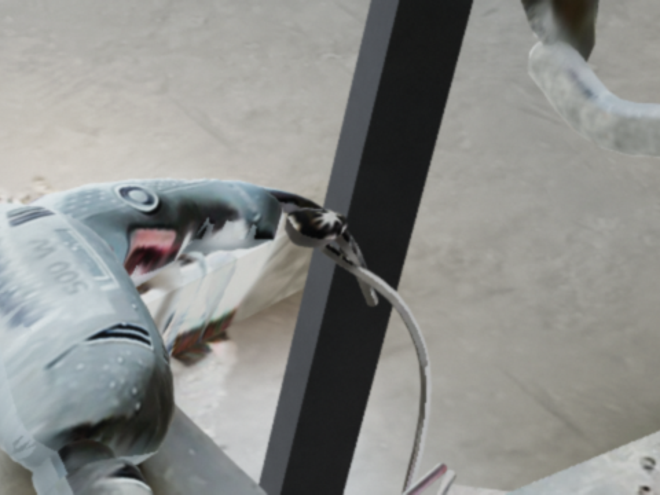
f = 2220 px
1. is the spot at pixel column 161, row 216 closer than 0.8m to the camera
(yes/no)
no
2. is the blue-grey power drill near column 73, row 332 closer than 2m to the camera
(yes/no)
yes
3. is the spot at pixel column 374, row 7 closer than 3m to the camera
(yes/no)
yes
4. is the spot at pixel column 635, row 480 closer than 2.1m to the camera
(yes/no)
yes
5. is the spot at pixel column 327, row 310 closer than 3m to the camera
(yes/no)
yes
